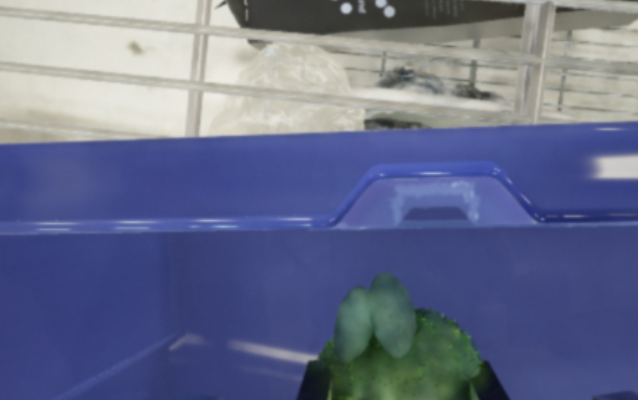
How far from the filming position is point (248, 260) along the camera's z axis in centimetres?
20.8

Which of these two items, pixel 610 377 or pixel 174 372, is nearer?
pixel 610 377

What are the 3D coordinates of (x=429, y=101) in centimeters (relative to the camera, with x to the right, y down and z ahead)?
(11.9, -10.7, 66.0)

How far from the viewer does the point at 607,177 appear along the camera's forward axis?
6.9 cm

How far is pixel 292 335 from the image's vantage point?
8.11 inches

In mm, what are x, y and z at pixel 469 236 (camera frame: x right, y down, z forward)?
(48, 12, 194)

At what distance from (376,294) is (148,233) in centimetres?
8.2

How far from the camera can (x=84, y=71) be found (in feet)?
0.749

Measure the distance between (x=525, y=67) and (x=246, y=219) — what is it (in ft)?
0.575

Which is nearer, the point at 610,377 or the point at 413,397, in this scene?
the point at 413,397

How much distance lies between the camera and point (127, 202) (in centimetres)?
8.0

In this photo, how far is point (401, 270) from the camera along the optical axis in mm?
198

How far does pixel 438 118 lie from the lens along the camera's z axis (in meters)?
0.707

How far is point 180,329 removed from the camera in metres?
0.213

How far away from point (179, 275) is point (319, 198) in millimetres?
147

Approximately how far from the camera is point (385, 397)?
0.147 meters

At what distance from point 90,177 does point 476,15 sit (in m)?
0.635

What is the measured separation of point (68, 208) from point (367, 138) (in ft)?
0.129

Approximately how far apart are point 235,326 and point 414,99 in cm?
49.5

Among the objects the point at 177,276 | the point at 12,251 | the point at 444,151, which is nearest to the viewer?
the point at 444,151

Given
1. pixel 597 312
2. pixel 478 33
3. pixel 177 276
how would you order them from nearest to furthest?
pixel 597 312 → pixel 177 276 → pixel 478 33

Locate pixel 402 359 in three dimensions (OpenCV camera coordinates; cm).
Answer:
(2.1, 3.9, 15.0)
